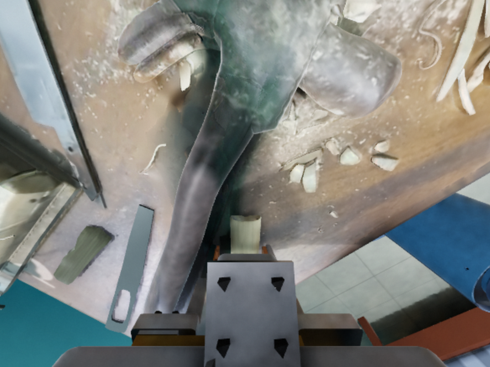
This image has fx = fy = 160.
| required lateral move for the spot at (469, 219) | right |
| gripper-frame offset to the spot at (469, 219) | right: 0.40 m; down: 0.04 m; forward: 0.14 m |
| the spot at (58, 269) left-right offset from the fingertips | left: 0.17 m |
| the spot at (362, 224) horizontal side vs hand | right |
